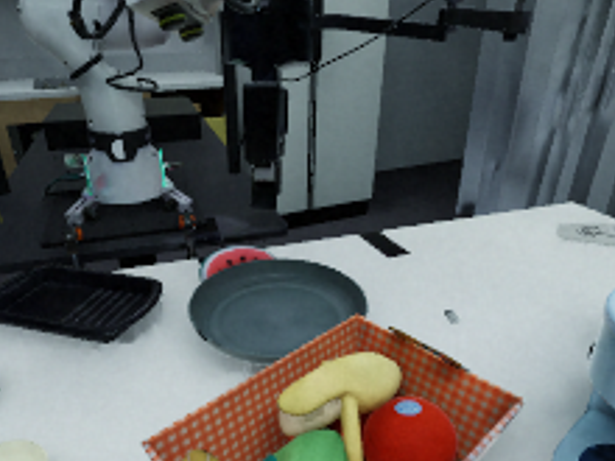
closest between the yellow toy banana at (367, 384) and the spot at (6, 227): The yellow toy banana at (367, 384).
farther object (the red plush apple at (403, 442) | the spot at (163, 37)): The spot at (163, 37).
the spot at (521, 454) observed depth: 462 millimeters.
